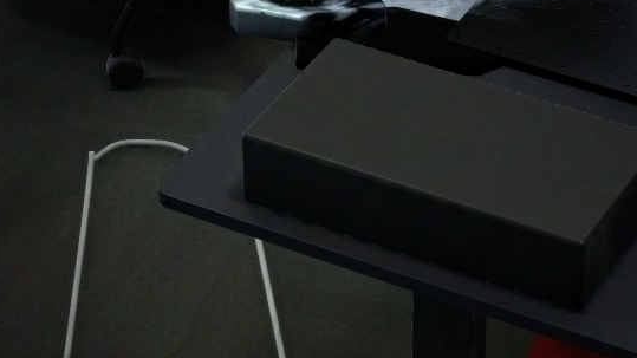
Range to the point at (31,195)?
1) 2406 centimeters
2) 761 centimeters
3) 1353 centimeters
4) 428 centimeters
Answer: 4
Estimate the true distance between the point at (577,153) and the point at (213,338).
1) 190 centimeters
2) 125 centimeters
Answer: 2
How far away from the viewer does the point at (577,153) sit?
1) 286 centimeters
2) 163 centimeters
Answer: 1
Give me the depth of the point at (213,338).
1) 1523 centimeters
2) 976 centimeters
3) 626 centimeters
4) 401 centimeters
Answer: 4
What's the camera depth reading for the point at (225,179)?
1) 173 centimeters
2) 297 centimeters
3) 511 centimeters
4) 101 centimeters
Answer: 2
